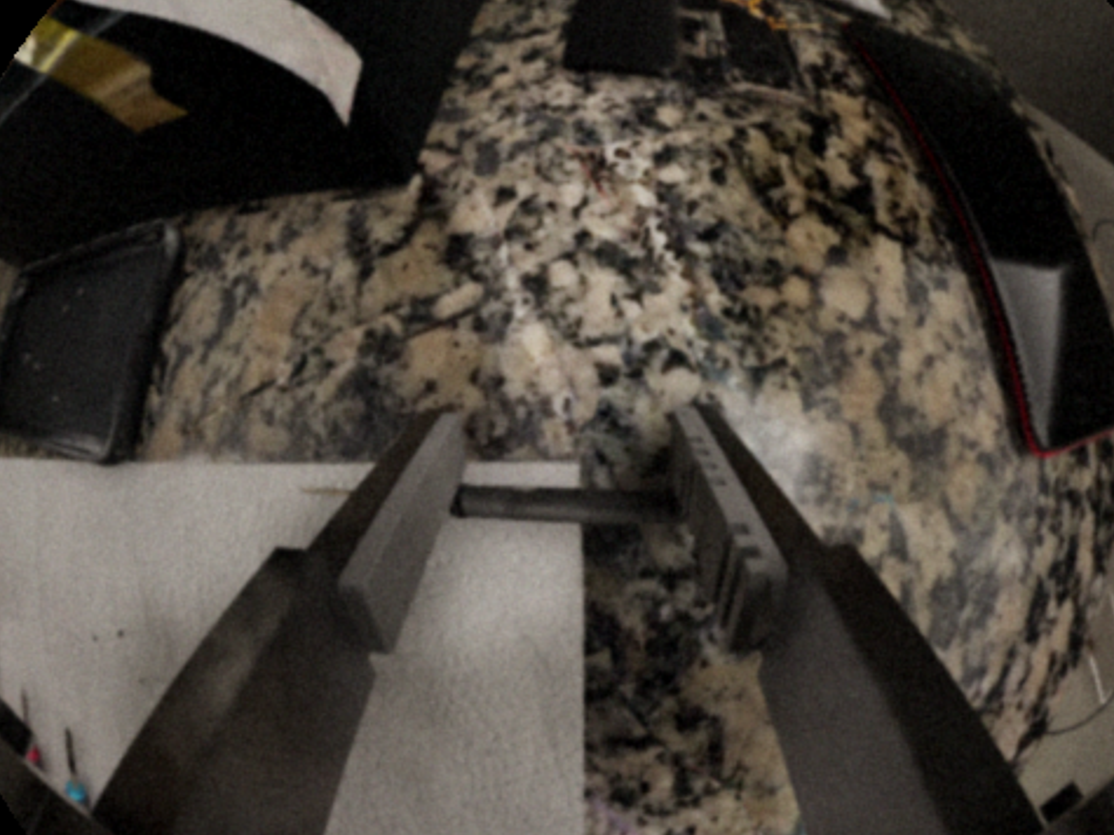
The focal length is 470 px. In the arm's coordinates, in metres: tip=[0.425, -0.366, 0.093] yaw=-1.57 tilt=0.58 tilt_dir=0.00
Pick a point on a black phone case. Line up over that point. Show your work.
Black phone case: at (76, 348)
Spot straight below the gripper: (569, 442)
Offset right in the image: about -0.165 m
Offset up in the image: about 0.033 m
Image right, in the arm's axes = (cos(yaw), sin(yaw)) = (cos(-1.57), sin(-1.57)) = (0.001, -1.000)
Image up, in the arm's axes = (-sin(yaw), cos(yaw)) = (1.000, 0.001)
Move = offset right * image right + offset up * image up = -0.165 * (0.001, -1.000) + 0.033 * (1.000, 0.001) = (0.033, 0.165) m
Goal = tip + move = (0.425, -0.366) + (0.033, 0.165) = (0.458, -0.201) m
Length of the move = sqrt(0.033^2 + 0.165^2) = 0.168 m
Lined up before the move (within 0.02 m)? 0.168 >= 0.02, so no
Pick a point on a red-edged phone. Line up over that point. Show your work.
Red-edged phone: at (1023, 252)
Spot straight below the gripper: (569, 442)
Offset right in the image: about 0.134 m
Offset up in the image: about 0.053 m
Image right, in the arm's axes = (cos(yaw), sin(yaw)) = (cos(-1.57), sin(-1.57)) = (0.001, -1.000)
Image up, in the arm's axes = (-sin(yaw), cos(yaw)) = (1.000, 0.001)
Move = offset right * image right + offset up * image up = 0.134 * (0.001, -1.000) + 0.053 * (1.000, 0.001) = (0.053, -0.134) m
Goal = tip + move = (0.425, -0.366) + (0.053, -0.134) = (0.478, -0.500) m
Length of the move = sqrt(0.053^2 + (-0.134)^2) = 0.144 m
Lined up before the move (within 0.02 m)? 0.144 >= 0.02, so no
